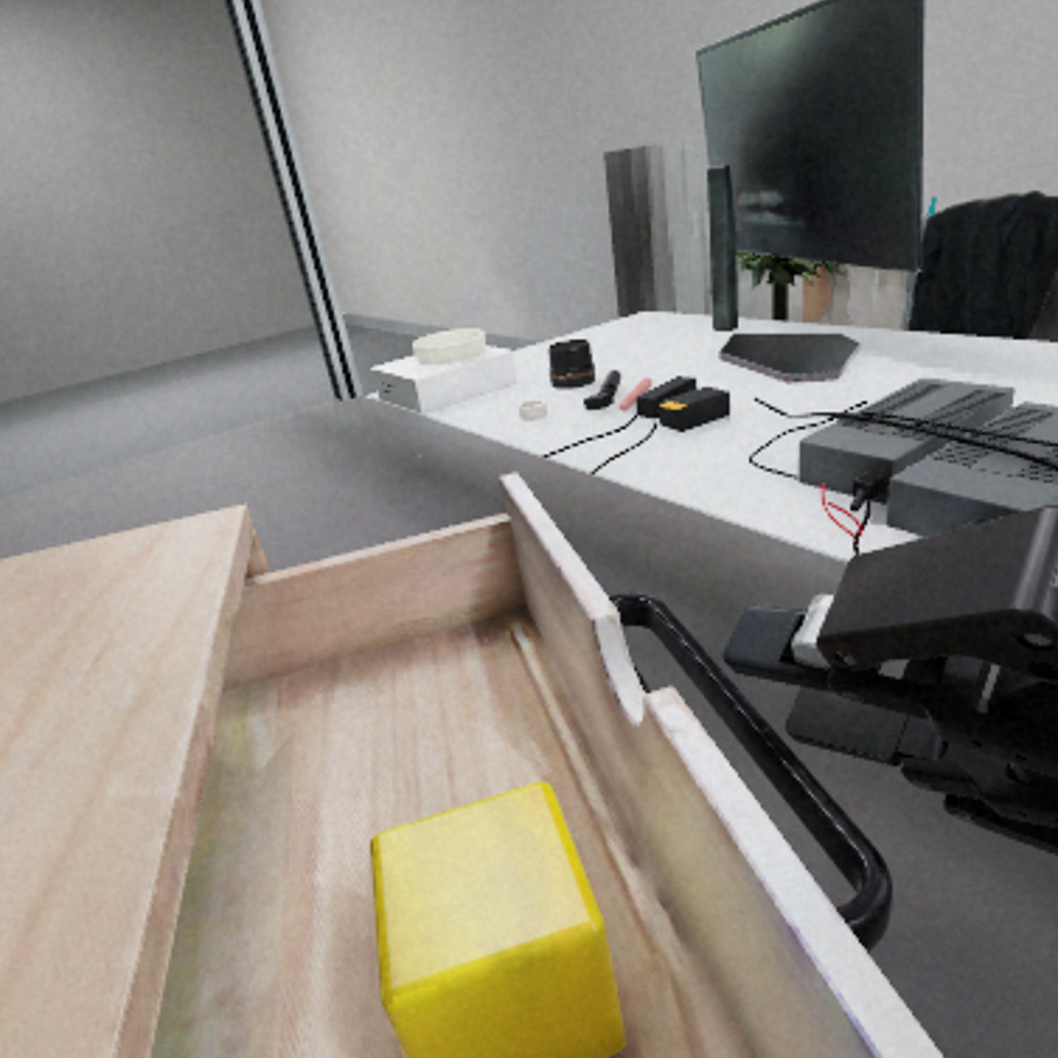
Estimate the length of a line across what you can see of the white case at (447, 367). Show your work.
True size ≈ 23.8 cm
Edges: (376, 390), (505, 350)
Size in the image = sqrt((505 - 376)^2 + (390 - 350)^2) = 135 px
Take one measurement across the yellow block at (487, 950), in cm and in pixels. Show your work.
True size ≈ 5.0 cm
Edges: (378, 986), (600, 913)
Size in the image = sqrt((600 - 378)^2 + (986 - 913)^2) = 234 px
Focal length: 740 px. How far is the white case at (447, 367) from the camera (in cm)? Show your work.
Distance from the camera = focal length * true size / size in the image = 740 * 23.8 / 135 = 130.5 cm
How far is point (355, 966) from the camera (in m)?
0.219
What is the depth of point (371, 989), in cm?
21.2
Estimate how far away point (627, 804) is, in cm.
25.7
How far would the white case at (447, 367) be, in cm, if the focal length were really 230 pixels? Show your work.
Distance from the camera = focal length * true size / size in the image = 230 * 23.8 / 135 = 40.5 cm
